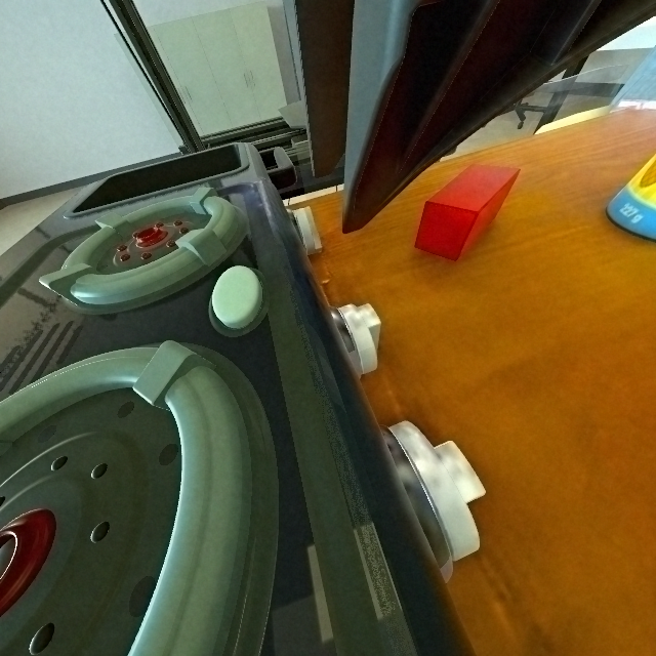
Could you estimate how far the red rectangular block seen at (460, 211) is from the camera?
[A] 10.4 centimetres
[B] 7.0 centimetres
[A] 10.4 centimetres
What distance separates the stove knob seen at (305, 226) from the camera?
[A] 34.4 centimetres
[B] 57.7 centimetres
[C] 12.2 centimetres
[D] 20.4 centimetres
[C] 12.2 centimetres
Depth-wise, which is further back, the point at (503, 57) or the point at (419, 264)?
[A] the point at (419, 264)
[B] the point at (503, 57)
[A] the point at (419, 264)
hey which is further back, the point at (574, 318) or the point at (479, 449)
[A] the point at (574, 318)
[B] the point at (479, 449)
[A] the point at (574, 318)
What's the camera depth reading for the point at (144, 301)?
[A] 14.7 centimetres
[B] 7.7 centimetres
[B] 7.7 centimetres
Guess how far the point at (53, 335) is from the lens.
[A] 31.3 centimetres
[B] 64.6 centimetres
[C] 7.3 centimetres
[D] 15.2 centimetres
[C] 7.3 centimetres
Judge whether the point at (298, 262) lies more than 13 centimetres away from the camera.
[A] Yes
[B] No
[B] No
